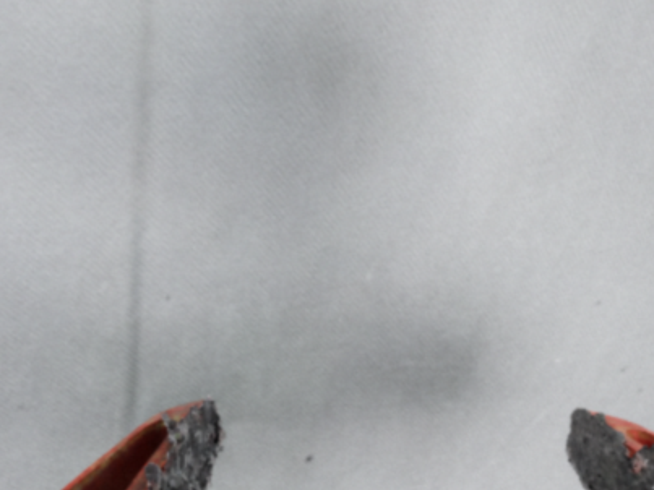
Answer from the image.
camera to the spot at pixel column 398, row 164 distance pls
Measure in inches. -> 4.3 in
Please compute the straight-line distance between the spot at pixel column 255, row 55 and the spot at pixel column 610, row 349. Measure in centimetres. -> 12.7 cm
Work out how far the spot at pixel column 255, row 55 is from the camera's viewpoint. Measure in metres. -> 0.099 m
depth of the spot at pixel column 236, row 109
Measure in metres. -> 0.101 m
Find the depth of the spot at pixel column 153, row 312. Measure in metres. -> 0.110 m
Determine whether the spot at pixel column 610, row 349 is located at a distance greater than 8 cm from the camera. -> yep
